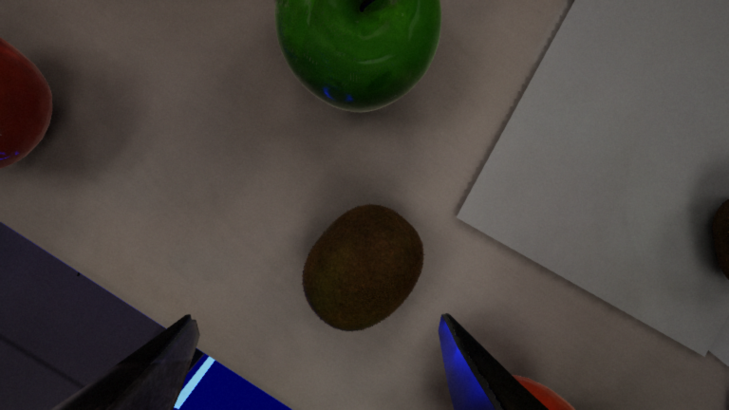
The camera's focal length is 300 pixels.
the depth at the brown kiwi at (x=339, y=270)?
(A) 6 inches (B) 3 inches (C) 1 inch
Answer: (A)
Say how far the spot at pixel (x=580, y=309) is from the brown kiwi at (x=339, y=270).
(A) 7 inches (B) 4 inches
Answer: (A)
Which one's further back, the spot at pixel (x=12, y=336) or the spot at pixel (x=580, y=309)?
(A) the spot at pixel (x=12, y=336) (B) the spot at pixel (x=580, y=309)
Answer: (A)
